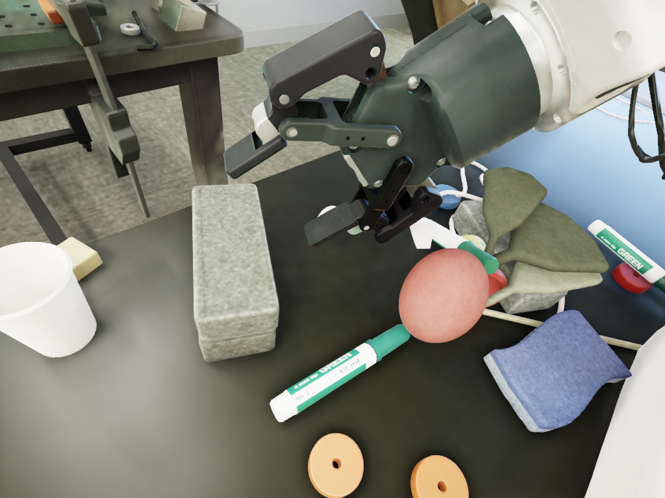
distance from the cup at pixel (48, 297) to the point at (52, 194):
140.7 centimetres
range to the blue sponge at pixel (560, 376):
27.1 centimetres
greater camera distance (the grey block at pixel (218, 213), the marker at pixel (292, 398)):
the grey block
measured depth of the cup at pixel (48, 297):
19.6 centimetres
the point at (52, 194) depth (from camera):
127.4 centimetres
